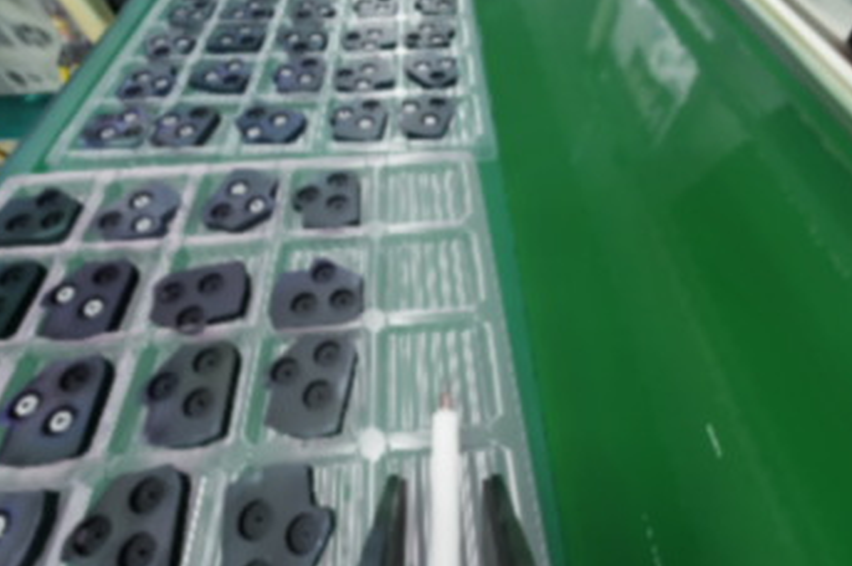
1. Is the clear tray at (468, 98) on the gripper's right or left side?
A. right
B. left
A. right
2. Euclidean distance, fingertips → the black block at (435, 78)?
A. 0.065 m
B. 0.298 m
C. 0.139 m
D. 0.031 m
B. 0.298 m
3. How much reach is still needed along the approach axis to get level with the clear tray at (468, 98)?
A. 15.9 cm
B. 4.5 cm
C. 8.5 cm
A. 15.9 cm
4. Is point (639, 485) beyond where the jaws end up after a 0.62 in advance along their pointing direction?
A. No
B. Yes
B. Yes
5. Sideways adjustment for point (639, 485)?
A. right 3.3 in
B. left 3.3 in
A. right 3.3 in
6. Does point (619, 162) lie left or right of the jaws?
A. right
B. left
A. right
